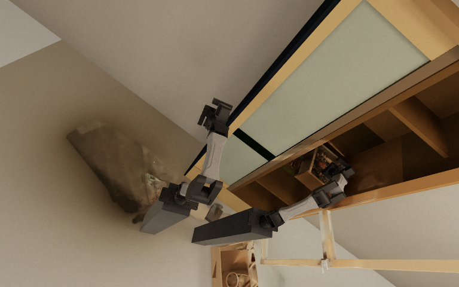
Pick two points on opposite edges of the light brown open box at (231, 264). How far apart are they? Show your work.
Real size ≈ 43.2 cm
Edges: (211, 265), (255, 263)
Size in pixels = √((255 - 211)² + (265 - 263)²) = 44 px
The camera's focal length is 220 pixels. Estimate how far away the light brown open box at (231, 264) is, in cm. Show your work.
Depth = focal length · real size / size in pixels = 220 · 43.2 / 44 = 216.0 cm
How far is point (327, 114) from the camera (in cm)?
108.0
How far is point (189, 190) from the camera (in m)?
0.748
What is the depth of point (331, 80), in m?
0.953
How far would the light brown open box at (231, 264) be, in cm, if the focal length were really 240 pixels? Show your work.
Depth = focal length · real size / size in pixels = 240 · 43.2 / 44 = 235.6 cm
